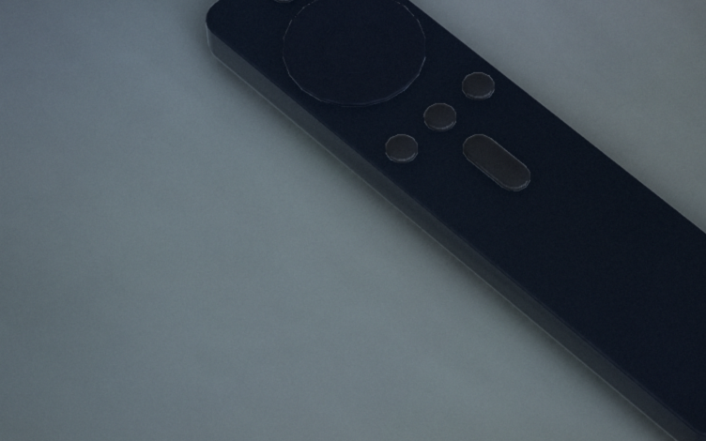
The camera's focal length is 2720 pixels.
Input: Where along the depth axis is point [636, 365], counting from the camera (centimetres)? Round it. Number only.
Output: 54
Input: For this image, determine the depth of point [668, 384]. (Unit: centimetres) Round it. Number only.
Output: 54
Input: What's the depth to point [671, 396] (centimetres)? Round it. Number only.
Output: 54
